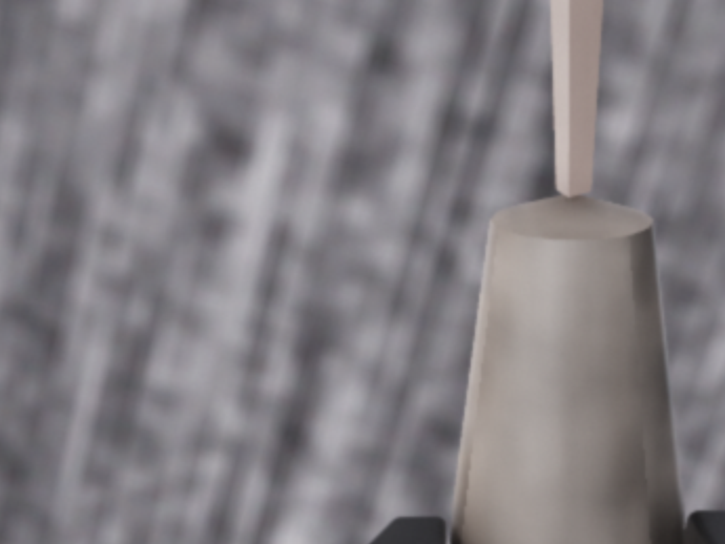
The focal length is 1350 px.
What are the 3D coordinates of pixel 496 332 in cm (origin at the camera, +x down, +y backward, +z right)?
(0.4, -9.6, 1.0)

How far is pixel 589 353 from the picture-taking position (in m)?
0.093

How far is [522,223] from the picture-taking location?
95 mm

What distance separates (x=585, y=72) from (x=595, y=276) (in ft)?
0.048

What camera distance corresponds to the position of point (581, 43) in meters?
0.093

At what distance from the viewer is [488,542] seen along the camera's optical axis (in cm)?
9.9

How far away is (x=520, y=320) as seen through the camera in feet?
0.310

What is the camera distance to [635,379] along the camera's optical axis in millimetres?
94

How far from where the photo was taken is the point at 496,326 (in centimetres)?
9.6

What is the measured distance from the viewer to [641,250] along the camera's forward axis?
0.308 feet

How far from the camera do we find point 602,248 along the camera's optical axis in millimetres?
92

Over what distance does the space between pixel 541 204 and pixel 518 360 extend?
1.1 cm

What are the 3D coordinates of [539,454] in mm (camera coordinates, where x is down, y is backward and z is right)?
(13, -95, 13)

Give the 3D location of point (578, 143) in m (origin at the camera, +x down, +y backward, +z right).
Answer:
(-0.009, -0.095, 0.016)
